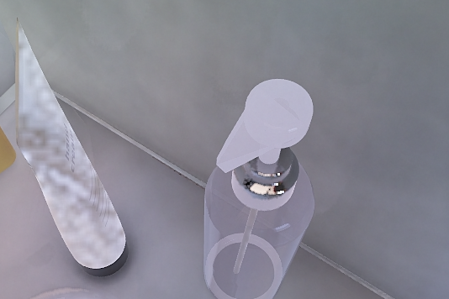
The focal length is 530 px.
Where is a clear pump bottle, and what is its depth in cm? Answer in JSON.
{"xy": [280, 212], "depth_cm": 25.1}
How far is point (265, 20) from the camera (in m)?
0.236
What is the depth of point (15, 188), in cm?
42.2
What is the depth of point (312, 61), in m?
0.238
